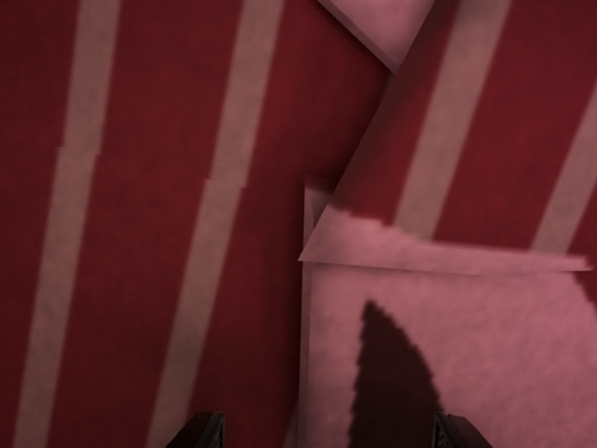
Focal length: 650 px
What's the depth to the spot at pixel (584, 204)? 108 mm
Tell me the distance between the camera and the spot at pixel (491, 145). 98 mm
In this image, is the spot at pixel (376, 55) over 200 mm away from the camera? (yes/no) no
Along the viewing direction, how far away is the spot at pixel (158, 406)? 129 mm
